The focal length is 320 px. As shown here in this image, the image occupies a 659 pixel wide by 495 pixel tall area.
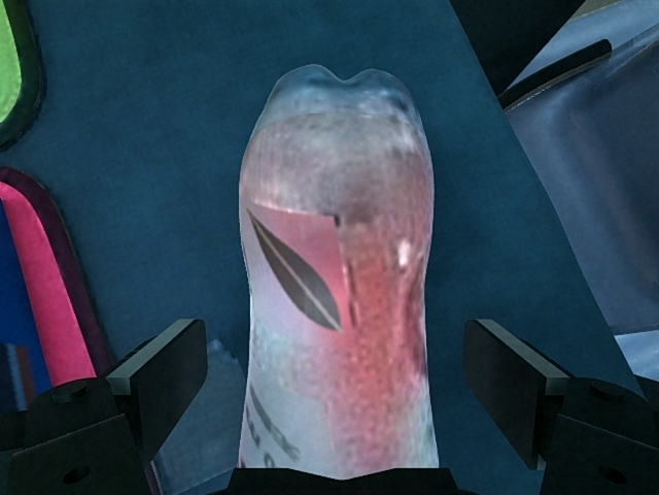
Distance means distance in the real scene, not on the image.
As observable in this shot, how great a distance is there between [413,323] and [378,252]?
2.3 cm

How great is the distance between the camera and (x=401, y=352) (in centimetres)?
8.4

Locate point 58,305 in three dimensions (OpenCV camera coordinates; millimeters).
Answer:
(-119, 26, 141)

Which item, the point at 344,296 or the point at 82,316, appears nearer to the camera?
the point at 344,296

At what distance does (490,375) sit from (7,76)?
239 mm

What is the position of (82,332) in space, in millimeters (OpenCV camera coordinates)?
(-107, 37, 139)

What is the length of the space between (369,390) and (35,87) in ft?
0.656

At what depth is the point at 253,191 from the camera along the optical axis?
0.299ft

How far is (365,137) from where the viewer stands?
0.083 meters

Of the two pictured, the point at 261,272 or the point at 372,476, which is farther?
the point at 261,272

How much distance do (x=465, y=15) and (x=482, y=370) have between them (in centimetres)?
28.6

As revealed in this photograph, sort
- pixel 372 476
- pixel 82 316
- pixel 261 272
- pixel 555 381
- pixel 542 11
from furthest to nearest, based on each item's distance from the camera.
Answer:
1. pixel 542 11
2. pixel 82 316
3. pixel 261 272
4. pixel 555 381
5. pixel 372 476

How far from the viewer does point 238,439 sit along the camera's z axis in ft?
0.448

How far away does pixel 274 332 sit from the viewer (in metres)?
0.086

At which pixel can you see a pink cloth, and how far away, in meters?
(45, 239), 0.144 meters

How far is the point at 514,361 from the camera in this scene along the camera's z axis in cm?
7.7

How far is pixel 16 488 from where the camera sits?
35mm

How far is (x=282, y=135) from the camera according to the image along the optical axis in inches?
3.39
